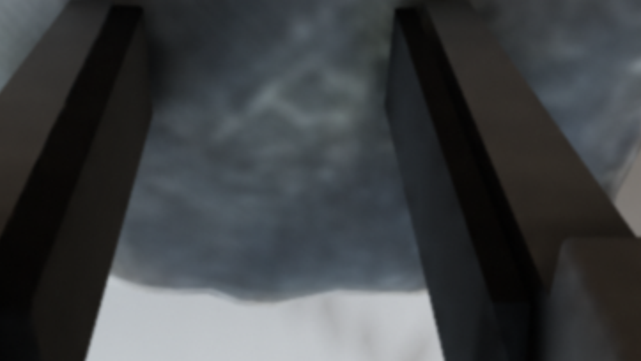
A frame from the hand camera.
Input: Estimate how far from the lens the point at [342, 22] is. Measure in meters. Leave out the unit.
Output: 0.077
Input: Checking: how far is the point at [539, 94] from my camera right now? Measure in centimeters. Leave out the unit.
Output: 8.7
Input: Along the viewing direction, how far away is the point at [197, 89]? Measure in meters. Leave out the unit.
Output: 0.081
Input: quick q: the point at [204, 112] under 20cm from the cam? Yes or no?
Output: yes
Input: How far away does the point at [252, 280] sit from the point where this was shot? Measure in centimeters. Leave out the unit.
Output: 10.8
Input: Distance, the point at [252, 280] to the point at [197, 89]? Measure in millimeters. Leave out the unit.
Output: 35
